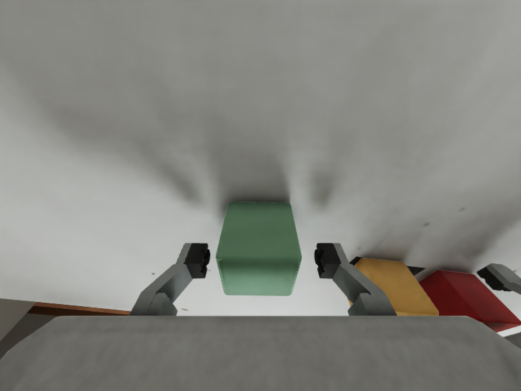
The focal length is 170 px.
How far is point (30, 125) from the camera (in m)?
0.097
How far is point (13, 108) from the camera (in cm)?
9.2
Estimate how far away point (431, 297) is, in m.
0.187
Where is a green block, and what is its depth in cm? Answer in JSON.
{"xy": [248, 252], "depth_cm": 9.5}
